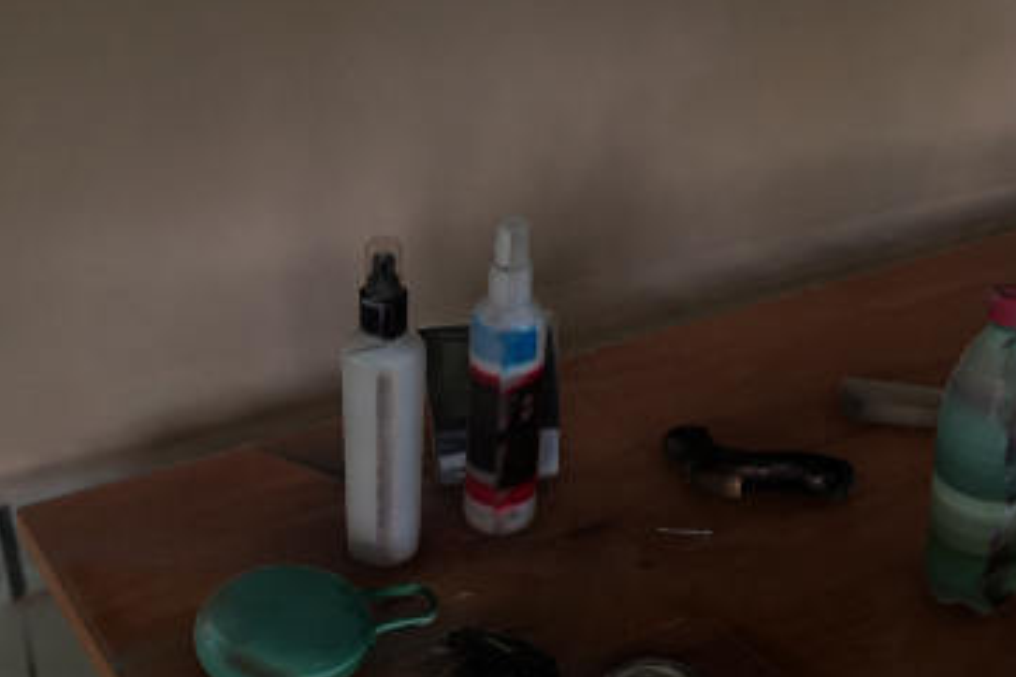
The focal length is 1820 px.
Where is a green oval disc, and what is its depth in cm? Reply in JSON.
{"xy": [276, 608], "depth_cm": 101.0}
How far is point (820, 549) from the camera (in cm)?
117.3
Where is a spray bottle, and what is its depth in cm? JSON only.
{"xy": [512, 318], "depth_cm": 107.5}
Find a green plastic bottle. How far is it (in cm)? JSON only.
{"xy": [994, 493], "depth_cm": 108.5}
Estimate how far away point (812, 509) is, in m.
1.209
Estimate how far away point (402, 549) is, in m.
1.114
